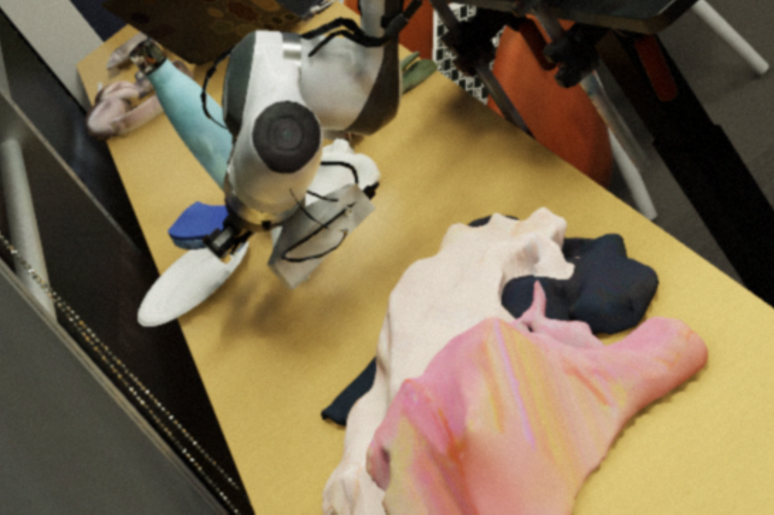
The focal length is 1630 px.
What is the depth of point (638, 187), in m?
3.058
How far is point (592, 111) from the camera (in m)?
2.387
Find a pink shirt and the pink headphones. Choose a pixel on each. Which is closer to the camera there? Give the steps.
Pink shirt: at (499, 403), depth: about 127.0 cm
Pink headphones: at (108, 109), depth: about 282.9 cm
Compare the depths: 127.0 < 282.9
Closer: pink shirt
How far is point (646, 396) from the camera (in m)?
1.280
